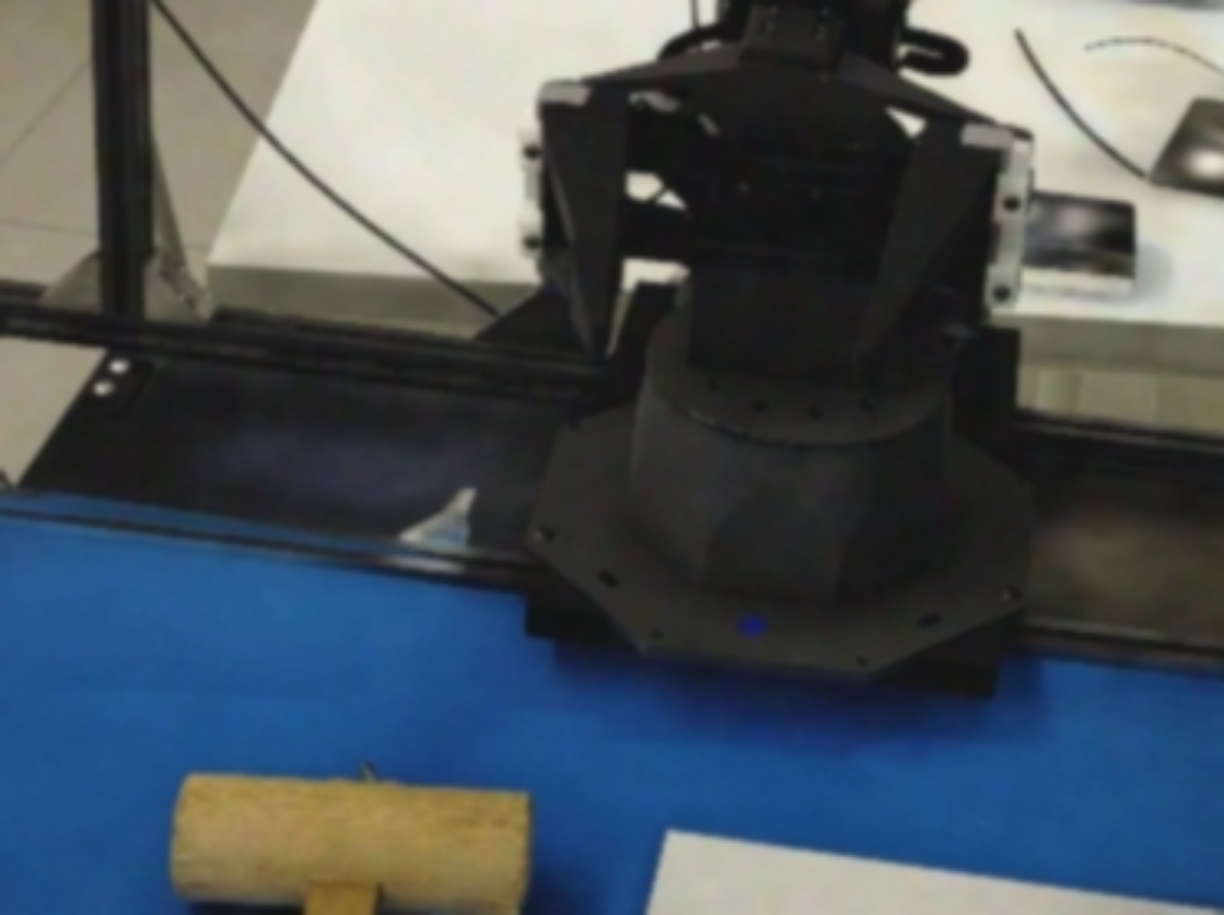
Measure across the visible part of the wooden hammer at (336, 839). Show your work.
Actual size ≈ 11.8 cm
Opposite edges: (174, 839), (530, 839)
Size in pixels = 530 - 174 = 356 px
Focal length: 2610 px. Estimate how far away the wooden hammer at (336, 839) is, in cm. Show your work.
Depth = focal length × actual size / size in pixels = 2610 × 11.8 / 356 = 86.5 cm
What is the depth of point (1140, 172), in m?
1.512
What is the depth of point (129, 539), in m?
1.051
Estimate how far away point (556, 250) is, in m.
0.770
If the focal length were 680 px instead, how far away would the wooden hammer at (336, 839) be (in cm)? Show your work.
Depth = focal length × actual size / size in pixels = 680 × 11.8 / 356 = 22.5 cm
